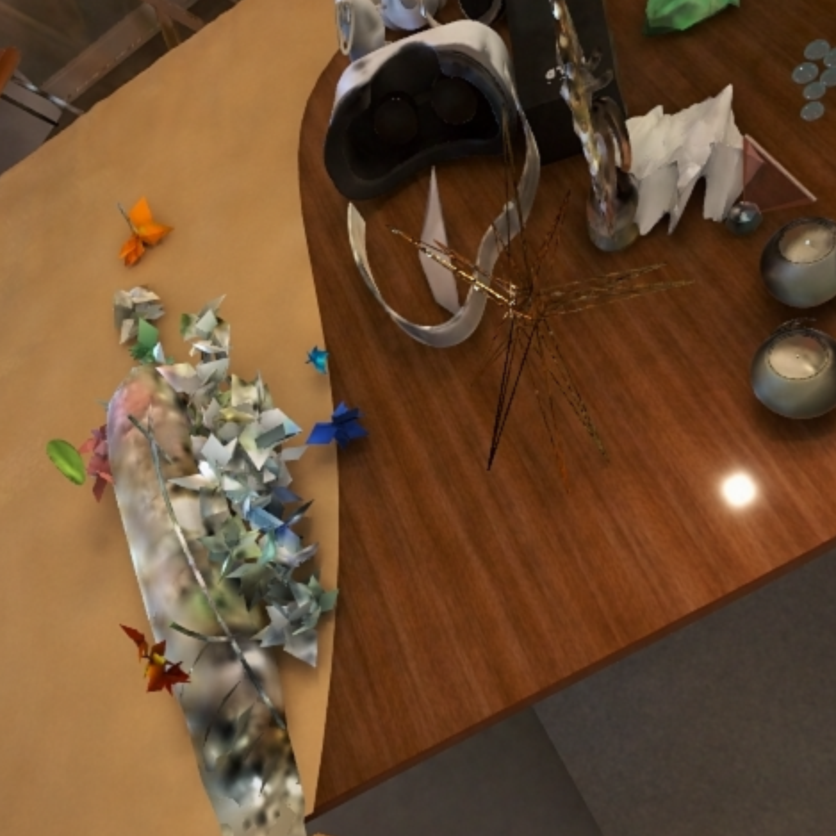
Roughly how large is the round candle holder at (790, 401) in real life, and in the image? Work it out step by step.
Actual size ≈ 6.1 cm
Opposite edges: (767, 406), (834, 338)
Size in pixels = √((834 − 767)² + (406 − 338)²) = 95 px
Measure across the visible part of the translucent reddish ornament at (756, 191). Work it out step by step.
Actual size ≈ 6.7 cm
Opposite edges: (725, 225), (782, 164)
Size in pixels = √((782 − 725)² + (225 − 164)²) = 83 px
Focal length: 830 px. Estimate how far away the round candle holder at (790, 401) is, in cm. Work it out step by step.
Distance from the camera = focal length × actual size / size in pixels = 830 × 6.1 / 95 = 53.3 cm
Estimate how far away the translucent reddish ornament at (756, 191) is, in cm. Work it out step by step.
Distance from the camera = focal length × actual size / size in pixels = 830 × 6.7 / 83 = 67.0 cm
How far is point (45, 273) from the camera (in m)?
1.019
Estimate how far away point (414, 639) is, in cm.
64.2
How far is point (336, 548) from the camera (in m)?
0.701
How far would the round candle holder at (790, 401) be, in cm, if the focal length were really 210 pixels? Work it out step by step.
Distance from the camera = focal length × actual size / size in pixels = 210 × 6.1 / 95 = 13.5 cm
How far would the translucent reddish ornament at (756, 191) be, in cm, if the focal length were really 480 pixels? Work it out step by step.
Distance from the camera = focal length × actual size / size in pixels = 480 × 6.7 / 83 = 38.7 cm
